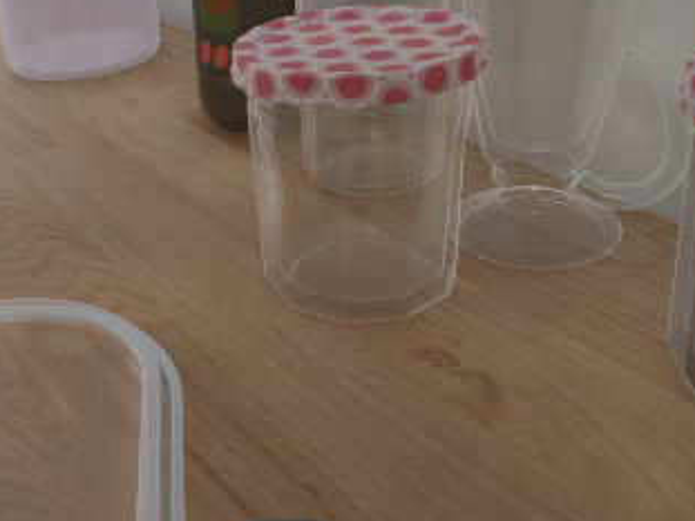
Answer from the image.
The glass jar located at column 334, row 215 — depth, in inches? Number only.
12.4

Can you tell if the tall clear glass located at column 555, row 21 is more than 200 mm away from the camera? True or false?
true

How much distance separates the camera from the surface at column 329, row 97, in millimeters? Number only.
289

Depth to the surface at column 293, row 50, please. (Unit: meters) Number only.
0.318

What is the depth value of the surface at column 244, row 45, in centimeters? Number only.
32.0

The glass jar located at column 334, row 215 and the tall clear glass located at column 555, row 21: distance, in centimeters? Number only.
9.9

